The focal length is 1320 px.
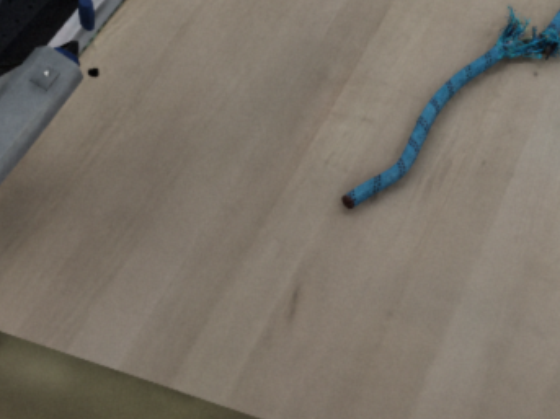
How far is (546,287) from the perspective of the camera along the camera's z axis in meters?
1.013

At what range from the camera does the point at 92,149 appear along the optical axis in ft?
3.703

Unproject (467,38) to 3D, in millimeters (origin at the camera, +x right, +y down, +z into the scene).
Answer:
(173, -158, 1210)

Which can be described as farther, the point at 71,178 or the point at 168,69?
the point at 168,69

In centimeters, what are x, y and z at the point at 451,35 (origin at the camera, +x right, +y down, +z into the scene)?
(15.8, -16.2, 121.4)

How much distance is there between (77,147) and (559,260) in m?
0.413

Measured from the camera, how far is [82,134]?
3.743 feet

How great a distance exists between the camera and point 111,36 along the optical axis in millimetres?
1225

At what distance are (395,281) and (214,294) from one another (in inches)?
5.51

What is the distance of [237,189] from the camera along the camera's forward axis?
3.583 ft

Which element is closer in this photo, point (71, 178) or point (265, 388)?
point (265, 388)

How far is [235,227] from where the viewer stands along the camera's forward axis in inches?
41.92

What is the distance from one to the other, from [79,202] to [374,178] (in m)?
0.241

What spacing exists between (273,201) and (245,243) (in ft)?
0.163

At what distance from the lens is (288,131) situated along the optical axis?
1.136 m

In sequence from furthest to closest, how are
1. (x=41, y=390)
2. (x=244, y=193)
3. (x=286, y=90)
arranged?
1. (x=286, y=90)
2. (x=244, y=193)
3. (x=41, y=390)

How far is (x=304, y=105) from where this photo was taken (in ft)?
3.796
